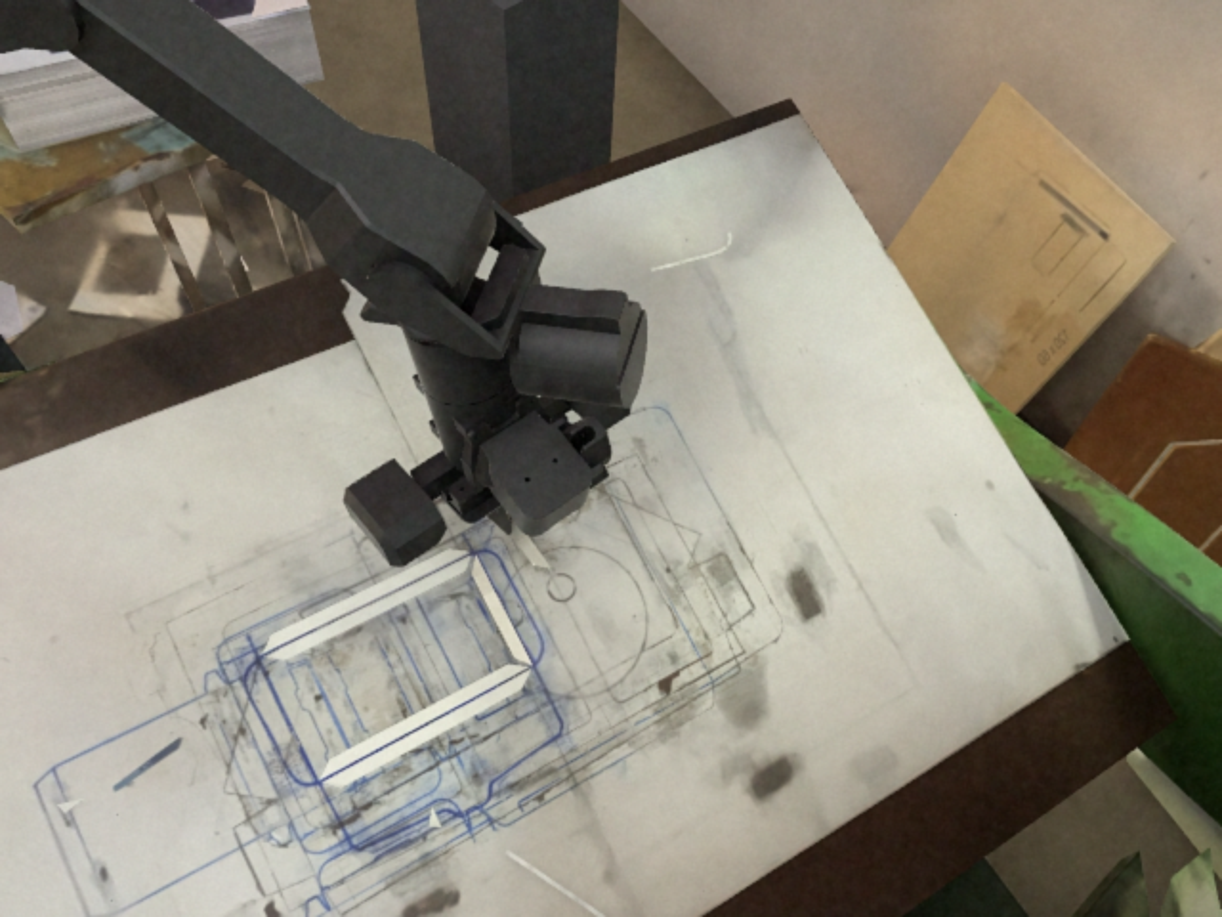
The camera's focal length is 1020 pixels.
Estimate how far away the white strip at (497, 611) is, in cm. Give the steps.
Real span ≈ 7.7 cm
Endpoints: (473, 564), (523, 660)
Apparent span = √((523 − 473)² + (660 − 564)²) = 108 px
Distance = focal length × real span ÷ apparent span = 1020 × 7.7 ÷ 108 = 72.7 cm
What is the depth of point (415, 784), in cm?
68.6
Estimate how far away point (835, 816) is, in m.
0.740
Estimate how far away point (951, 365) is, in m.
0.876
